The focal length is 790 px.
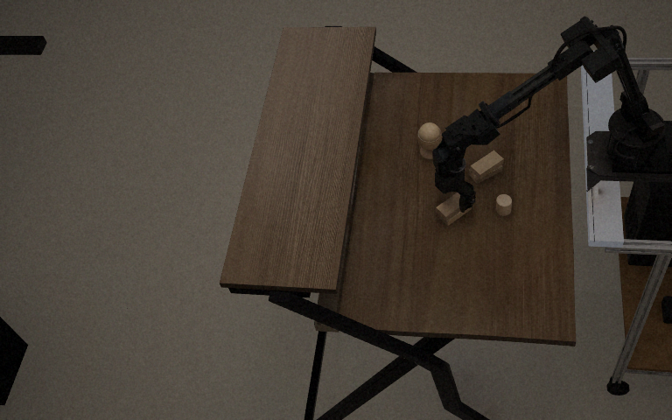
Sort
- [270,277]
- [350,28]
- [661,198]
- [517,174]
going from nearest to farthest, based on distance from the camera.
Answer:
[270,277]
[517,174]
[350,28]
[661,198]

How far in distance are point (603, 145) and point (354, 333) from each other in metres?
0.639

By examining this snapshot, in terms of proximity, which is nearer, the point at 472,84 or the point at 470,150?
the point at 470,150

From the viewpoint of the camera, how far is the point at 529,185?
60.67 inches

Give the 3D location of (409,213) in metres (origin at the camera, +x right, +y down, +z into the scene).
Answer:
(0.143, 0.008, 1.538)

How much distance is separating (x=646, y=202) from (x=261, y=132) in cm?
91.7

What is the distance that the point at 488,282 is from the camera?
1.430 meters

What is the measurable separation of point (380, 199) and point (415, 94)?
0.285 metres

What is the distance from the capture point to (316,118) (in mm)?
1534

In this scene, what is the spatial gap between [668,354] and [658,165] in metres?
0.593

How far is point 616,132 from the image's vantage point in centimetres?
148.4

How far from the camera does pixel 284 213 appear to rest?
141.2 centimetres

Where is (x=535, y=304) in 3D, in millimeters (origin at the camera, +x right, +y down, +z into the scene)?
(349, 165, 1393)

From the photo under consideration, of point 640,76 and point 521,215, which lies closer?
point 521,215

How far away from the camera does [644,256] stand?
1.982 meters

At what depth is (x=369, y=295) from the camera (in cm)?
144.6

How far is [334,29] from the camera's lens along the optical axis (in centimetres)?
167.4

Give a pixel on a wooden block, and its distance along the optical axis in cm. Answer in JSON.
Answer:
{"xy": [482, 166], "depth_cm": 154.5}
